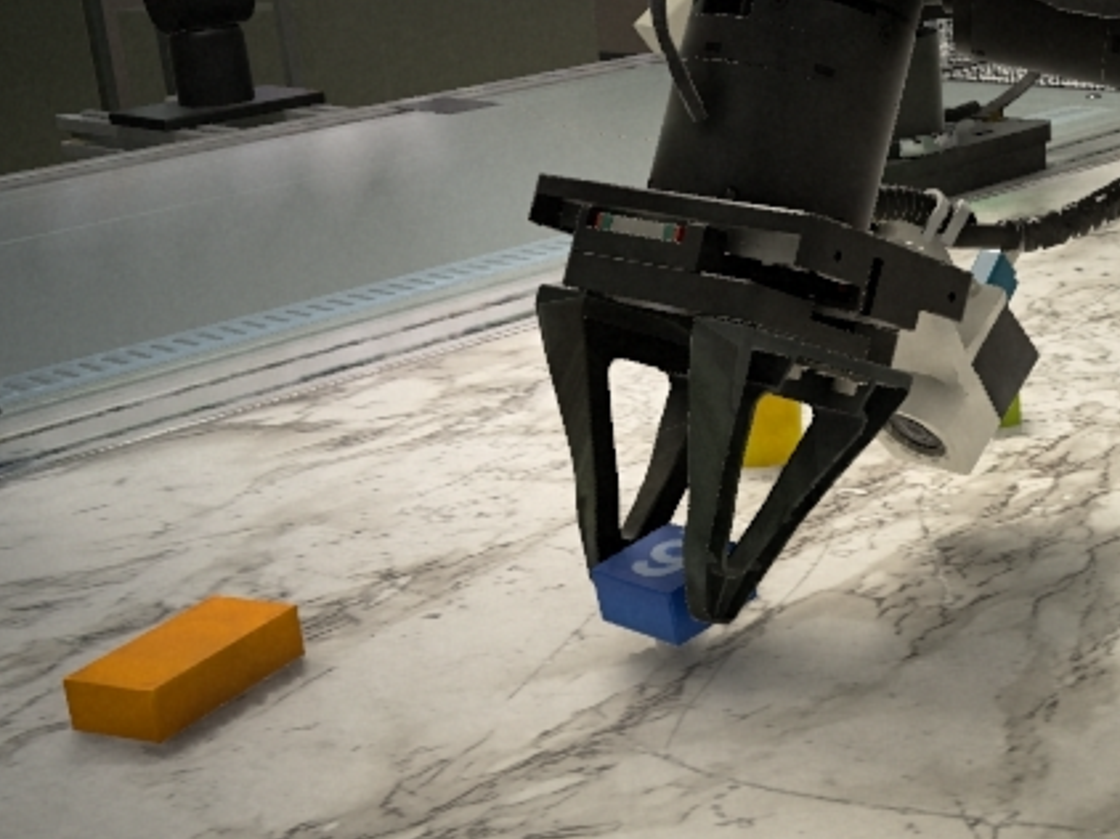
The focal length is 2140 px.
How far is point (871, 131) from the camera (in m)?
0.529
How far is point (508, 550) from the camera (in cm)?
63.9
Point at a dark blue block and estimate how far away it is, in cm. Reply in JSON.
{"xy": [656, 572], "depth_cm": 54.0}
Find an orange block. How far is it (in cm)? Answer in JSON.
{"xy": [205, 654], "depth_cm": 53.8}
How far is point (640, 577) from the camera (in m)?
0.539
